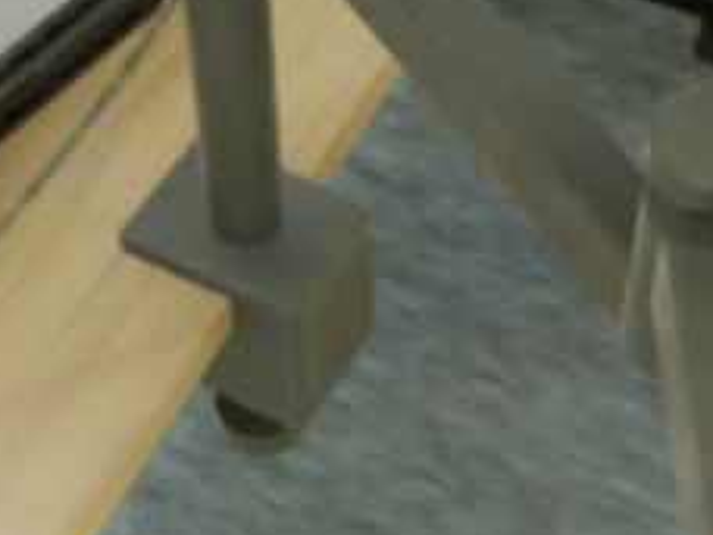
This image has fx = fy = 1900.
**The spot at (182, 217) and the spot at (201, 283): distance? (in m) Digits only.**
0.03

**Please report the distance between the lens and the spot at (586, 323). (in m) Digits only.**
1.64

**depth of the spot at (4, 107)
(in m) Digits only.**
0.74

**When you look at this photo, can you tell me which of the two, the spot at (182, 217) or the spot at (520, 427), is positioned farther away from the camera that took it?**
spot at (520, 427)

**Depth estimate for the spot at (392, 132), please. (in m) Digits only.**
1.77

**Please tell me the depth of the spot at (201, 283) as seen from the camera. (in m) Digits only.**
0.71

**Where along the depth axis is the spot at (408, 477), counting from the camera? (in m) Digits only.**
1.54

